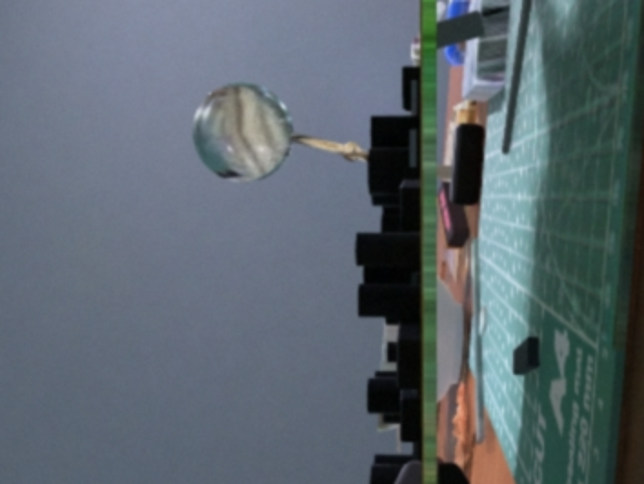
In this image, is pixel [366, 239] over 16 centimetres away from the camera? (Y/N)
N.
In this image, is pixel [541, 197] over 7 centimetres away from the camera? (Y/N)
Y.
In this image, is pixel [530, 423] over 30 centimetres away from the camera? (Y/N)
N.
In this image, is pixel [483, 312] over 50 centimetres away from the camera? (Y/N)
N.
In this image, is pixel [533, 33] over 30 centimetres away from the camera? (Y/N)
N.
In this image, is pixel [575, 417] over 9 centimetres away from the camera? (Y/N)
Y.
